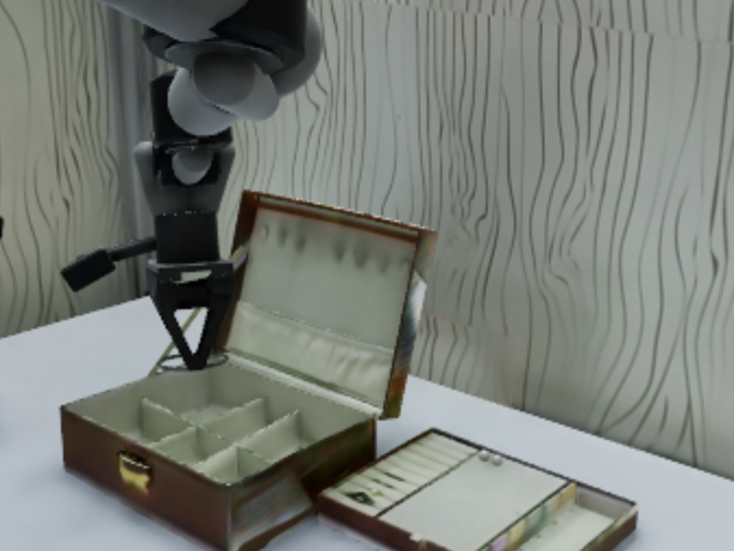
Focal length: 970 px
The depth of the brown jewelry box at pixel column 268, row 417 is 960 mm.
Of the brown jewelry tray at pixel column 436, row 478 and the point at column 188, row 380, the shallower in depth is the brown jewelry tray at pixel column 436, row 478.
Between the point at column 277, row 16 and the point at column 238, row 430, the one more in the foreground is the point at column 277, row 16.
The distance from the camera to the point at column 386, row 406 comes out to 866 mm.
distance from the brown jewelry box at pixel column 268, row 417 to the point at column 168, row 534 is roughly 188 mm
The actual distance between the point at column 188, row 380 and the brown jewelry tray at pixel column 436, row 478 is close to 298 mm.
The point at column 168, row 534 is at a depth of 798 mm.
